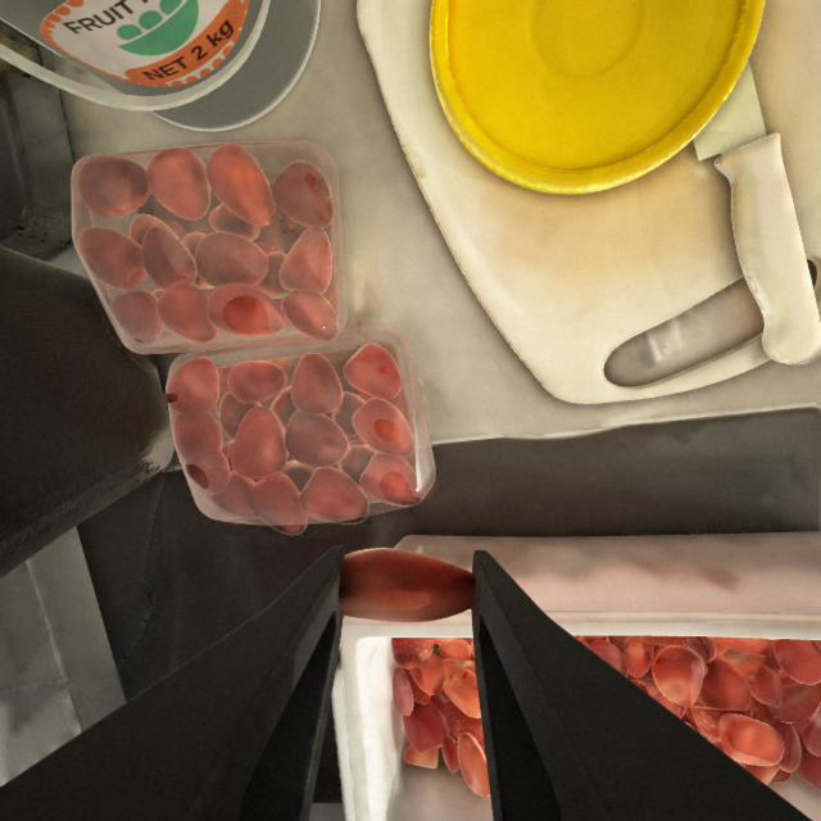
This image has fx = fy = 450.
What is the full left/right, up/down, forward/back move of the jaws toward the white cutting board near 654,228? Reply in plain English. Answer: Relative to the gripper's fingertips, the white cutting board near 654,228 is positioned 13.7 cm right, 7.4 cm up and 19.5 cm forward.
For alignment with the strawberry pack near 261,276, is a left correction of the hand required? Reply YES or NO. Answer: YES
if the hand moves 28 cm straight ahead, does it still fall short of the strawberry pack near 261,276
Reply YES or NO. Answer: NO
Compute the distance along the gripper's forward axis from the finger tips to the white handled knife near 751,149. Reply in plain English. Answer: Measured along the approach axis, the fingertips are short of the white handled knife near 751,149 by 18.1 cm.
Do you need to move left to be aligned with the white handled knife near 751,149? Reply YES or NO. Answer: NO
